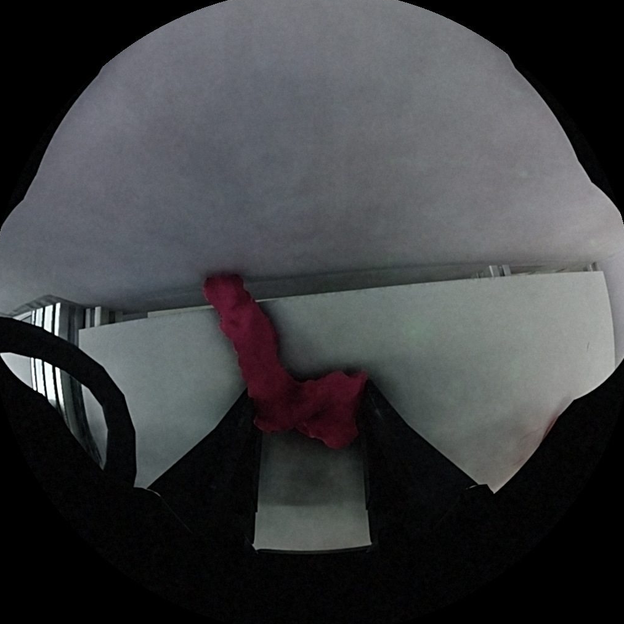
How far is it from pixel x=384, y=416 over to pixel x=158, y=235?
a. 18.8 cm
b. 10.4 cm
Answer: b
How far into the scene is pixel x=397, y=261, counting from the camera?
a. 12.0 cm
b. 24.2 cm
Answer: a
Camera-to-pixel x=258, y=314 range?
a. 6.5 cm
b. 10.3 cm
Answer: b
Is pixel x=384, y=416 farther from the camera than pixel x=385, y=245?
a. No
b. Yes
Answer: a
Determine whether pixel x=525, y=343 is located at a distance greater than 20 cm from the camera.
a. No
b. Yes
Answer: a
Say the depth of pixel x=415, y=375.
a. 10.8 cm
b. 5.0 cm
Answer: a
